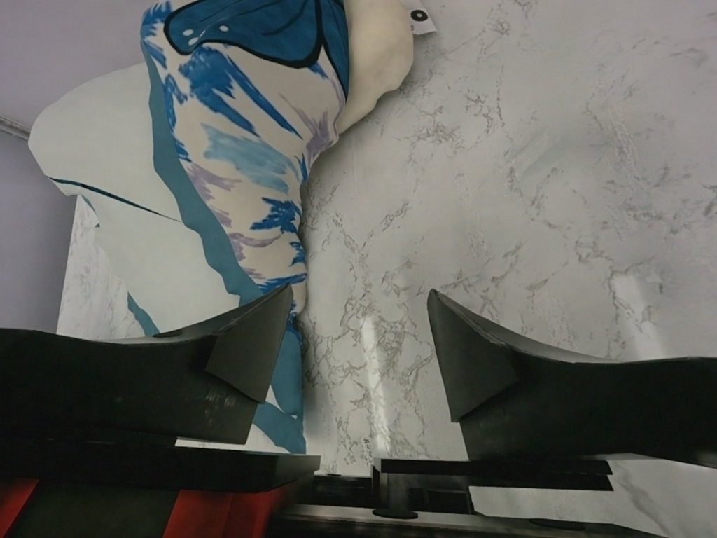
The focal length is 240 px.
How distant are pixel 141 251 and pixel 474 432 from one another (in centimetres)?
45.2

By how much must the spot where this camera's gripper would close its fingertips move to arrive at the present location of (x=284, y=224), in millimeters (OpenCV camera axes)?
(-83, -59, 130)

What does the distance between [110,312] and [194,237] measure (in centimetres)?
30.3

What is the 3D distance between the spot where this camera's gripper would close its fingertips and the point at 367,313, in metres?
0.12

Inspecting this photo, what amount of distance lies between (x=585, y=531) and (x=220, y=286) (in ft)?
1.24

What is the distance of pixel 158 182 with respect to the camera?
30.5 cm

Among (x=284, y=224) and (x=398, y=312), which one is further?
(x=284, y=224)

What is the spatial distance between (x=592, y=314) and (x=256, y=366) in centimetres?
23.5

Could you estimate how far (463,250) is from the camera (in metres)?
0.23

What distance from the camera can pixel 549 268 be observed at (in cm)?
19.8

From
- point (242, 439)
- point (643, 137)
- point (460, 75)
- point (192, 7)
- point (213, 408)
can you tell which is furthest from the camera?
point (460, 75)

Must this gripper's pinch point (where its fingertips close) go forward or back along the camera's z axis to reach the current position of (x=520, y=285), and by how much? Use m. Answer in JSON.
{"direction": "forward", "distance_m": 0.062}

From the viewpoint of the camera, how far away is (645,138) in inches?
7.35

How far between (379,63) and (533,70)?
14.4 cm

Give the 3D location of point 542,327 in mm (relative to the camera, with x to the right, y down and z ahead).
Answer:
(148, 47, 194)

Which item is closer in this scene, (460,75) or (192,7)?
(192,7)

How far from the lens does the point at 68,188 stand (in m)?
0.31

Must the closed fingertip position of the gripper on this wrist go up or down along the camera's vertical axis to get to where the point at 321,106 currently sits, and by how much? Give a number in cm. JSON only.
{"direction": "up", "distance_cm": 16.2}

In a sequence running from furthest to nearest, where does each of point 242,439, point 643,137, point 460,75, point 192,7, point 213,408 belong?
point 460,75
point 192,7
point 643,137
point 242,439
point 213,408

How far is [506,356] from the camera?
0.232 feet

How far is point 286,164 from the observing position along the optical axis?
0.774 ft

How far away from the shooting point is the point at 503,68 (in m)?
0.24

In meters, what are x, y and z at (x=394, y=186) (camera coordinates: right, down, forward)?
(0.040, -0.090, 0.265)

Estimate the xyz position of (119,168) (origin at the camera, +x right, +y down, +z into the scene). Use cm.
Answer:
(-29.5, -12.4, 29.8)

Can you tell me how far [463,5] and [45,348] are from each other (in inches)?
16.23

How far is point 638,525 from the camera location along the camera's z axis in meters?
0.16

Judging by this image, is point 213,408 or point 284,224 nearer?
point 213,408
